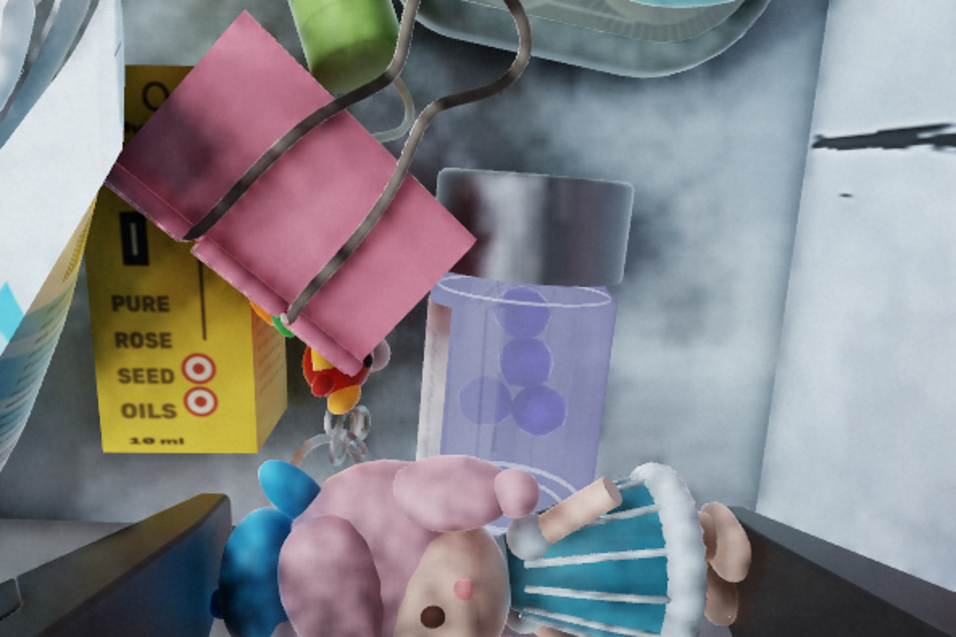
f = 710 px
To face the clear jar at pixel (563, 252) head-on, the arm should shift in its camera frame up.
For a straight-on approach to the pink binder clip at pixel (216, 139), shift the end effector four centimetres left and six centimetres up.
Counting only the direction the gripper points, the red animal key ring at pixel (326, 379) is ahead of the jaw tips by three centimetres.
To face the red animal key ring at pixel (326, 379) head-on, the arm should shift in its camera frame up.
